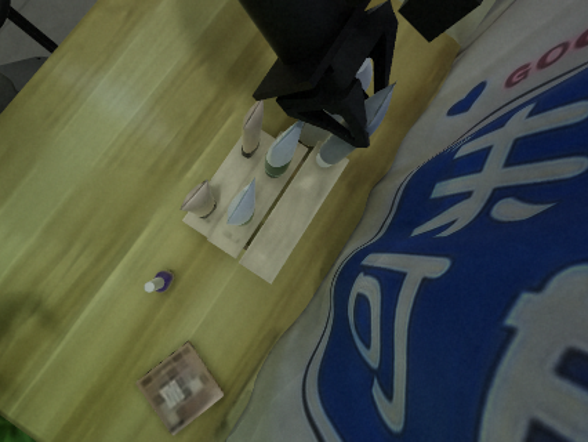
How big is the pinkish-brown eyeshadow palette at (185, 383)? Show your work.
True size ≈ 10.2 cm
Edge pixels: (153, 409), (208, 367)
Size in the image = √((208 − 153)² + (409 − 367)²) = 69 px
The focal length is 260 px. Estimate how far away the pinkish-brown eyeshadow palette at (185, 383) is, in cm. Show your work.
Depth = focal length × true size / size in the image = 260 × 10.2 / 69 = 38.4 cm
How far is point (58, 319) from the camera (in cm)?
41.9
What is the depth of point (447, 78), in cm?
49.3
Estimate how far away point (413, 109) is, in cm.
49.1
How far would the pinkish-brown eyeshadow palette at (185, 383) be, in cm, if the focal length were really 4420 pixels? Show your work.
Depth = focal length × true size / size in the image = 4420 × 10.2 / 69 = 653.4 cm
